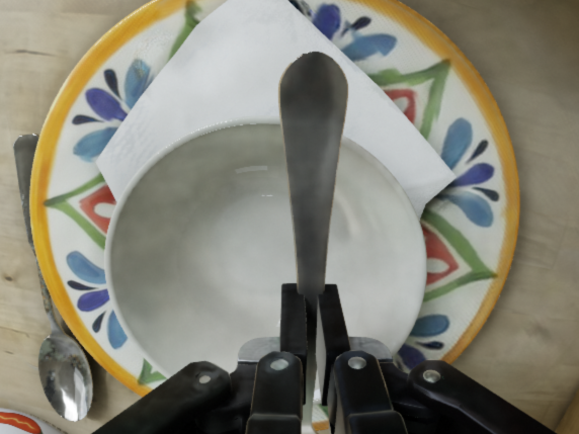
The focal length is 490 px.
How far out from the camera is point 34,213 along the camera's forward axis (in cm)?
24.4

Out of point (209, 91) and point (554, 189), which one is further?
point (554, 189)

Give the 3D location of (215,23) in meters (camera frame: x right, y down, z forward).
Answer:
(-0.034, -0.089, 0.214)

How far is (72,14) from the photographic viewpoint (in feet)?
0.746

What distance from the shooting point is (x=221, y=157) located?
0.218 metres

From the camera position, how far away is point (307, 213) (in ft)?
0.495

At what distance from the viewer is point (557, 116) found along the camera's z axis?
9.82 inches

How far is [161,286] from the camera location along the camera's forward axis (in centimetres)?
23.7

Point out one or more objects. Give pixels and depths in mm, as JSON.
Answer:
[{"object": "silver fork", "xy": [323, 113], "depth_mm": 146}]

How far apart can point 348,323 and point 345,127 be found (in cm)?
9.8

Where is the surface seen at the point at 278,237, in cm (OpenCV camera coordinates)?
(-0.5, 1.0, 25.5)

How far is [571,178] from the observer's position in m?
0.261

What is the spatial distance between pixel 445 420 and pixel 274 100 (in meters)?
0.163

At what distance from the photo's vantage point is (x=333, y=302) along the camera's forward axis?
0.150 meters

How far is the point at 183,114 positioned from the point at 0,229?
140 millimetres

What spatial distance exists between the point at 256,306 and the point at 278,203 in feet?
0.190
